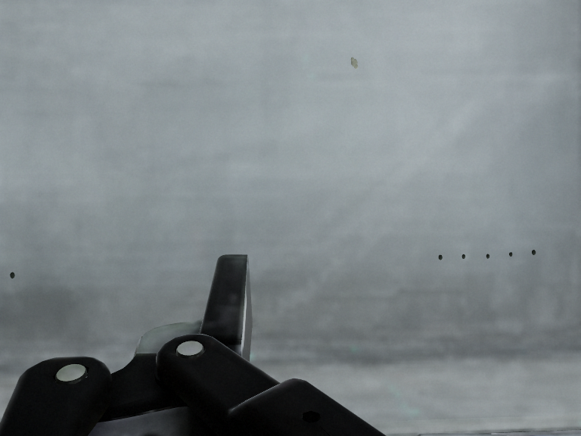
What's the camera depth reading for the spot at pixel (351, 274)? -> 37.7 cm
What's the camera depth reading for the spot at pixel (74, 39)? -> 38.1 cm
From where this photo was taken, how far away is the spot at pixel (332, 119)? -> 37.9 cm
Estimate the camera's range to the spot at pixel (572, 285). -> 37.5 cm
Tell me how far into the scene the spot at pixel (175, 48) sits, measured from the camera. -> 38.1 cm
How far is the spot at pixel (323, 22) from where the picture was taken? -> 38.1 cm
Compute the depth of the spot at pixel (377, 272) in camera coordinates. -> 37.7 cm
